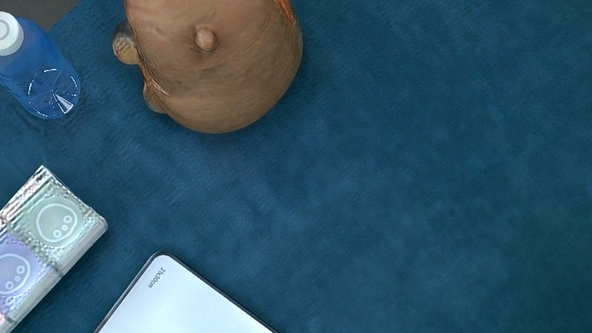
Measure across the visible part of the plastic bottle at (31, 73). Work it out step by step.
True span ≈ 5.2 cm
Endpoints: (9, 92), (59, 50)
Apparent span = √((59 − 9)² + (92 − 50)²) = 65 px
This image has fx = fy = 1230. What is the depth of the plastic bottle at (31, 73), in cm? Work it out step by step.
Depth = focal length × true span / apparent span = 1230 × 5.2 / 65 = 98.4 cm
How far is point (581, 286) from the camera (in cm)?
101.6
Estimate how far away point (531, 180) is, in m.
1.036
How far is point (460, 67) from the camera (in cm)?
105.8
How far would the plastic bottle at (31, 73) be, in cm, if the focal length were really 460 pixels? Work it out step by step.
Depth = focal length × true span / apparent span = 460 × 5.2 / 65 = 36.8 cm
